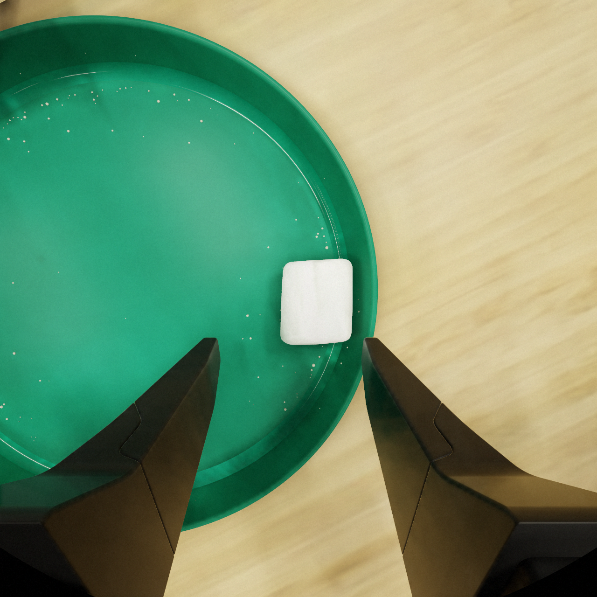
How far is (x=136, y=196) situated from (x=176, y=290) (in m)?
0.04

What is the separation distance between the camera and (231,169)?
0.493 ft

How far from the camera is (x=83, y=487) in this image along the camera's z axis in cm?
6.1

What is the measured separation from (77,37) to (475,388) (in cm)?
20.5

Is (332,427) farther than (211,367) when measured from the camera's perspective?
Yes

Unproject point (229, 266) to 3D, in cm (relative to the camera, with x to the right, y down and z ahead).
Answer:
(-2.8, -1.3, 15.4)

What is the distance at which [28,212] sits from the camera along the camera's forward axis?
5.77 inches

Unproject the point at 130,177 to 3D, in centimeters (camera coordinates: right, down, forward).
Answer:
(-6.4, -4.6, 14.7)

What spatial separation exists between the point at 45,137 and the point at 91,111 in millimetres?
20

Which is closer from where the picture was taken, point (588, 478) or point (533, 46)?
point (533, 46)

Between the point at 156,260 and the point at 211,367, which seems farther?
the point at 156,260

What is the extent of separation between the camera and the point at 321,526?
17.5cm

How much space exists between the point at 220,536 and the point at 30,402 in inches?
3.90

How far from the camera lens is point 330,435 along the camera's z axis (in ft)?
0.56

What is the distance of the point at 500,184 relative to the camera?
0.16 m

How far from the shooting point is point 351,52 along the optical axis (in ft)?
0.50

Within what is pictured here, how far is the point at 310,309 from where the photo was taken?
13.2 cm
